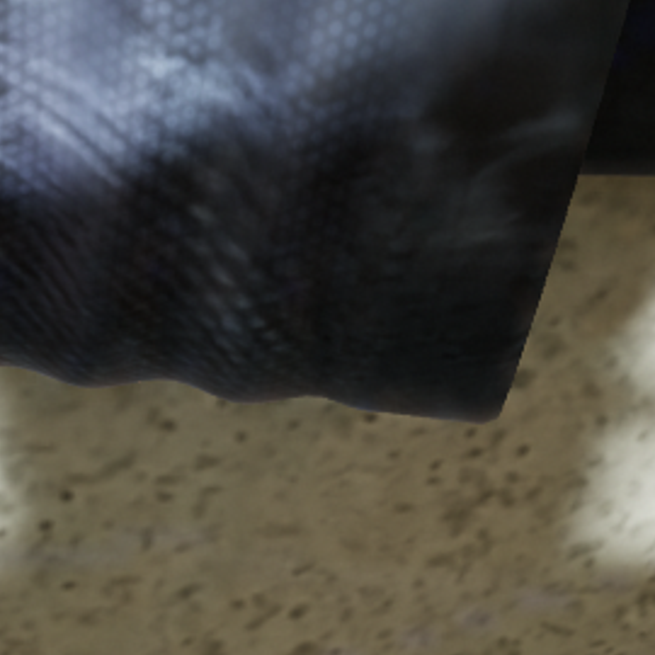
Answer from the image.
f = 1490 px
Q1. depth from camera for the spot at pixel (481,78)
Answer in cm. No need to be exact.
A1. 14 cm

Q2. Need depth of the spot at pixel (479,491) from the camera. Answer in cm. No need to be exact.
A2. 28 cm

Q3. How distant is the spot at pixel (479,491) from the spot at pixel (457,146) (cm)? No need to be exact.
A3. 15 cm

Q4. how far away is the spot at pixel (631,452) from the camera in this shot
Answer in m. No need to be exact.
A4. 0.28 m

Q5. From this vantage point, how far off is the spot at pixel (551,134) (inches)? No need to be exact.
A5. 5 in

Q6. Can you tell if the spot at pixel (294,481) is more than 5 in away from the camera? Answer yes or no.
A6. yes

